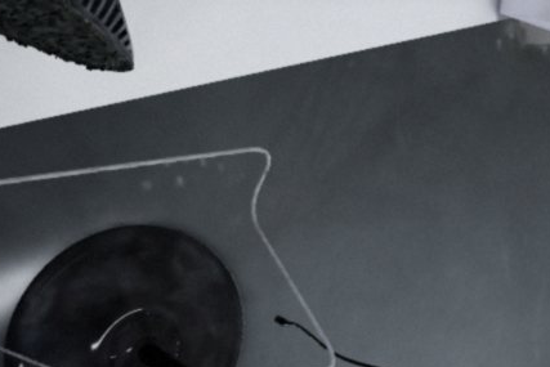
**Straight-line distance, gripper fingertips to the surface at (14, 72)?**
11.6 centimeters

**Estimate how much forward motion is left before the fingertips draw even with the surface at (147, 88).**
10.2 centimeters

